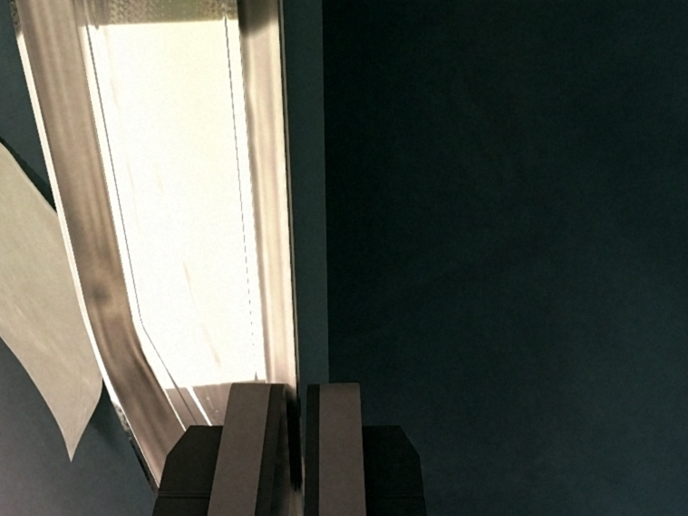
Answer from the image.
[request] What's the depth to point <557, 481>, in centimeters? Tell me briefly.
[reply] Along the camera's viewing axis, point <557, 481> is 18.9 centimeters out.
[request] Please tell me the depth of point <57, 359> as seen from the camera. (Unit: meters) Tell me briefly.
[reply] From the viewpoint of this photo, point <57, 359> is 0.394 meters away.
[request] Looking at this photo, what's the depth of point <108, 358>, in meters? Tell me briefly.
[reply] Seen from the camera, point <108, 358> lies at a depth of 0.295 meters.
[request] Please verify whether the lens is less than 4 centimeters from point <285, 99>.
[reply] no
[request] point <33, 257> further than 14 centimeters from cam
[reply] yes
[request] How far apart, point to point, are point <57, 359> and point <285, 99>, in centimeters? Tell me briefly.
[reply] The 3D distance between point <57, 359> and point <285, 99> comes to 34.3 centimeters.
